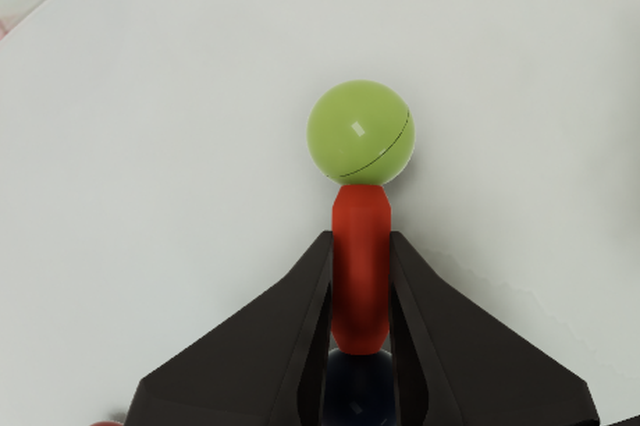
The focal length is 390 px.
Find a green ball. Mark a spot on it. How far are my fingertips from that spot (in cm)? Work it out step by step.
Where the fingertips would meet: pixel (361, 246), depth ≈ 11.5 cm
Green ball: pixel (349, 132), depth ≈ 10.6 cm
Forward = object depth - fingertip depth = 10.6 - 11.5 = -0.9 cm
Right of the fingertips ≈ -0.3 cm
Down from the fingertips ≈ -3.3 cm
Distance = √(forward² + right² + down²) = √((-0.9)² + (-0.3)² + (-3.3)²) = 3.4 cm
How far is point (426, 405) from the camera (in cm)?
8.2
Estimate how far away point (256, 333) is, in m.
0.056
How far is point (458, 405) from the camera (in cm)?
4.0
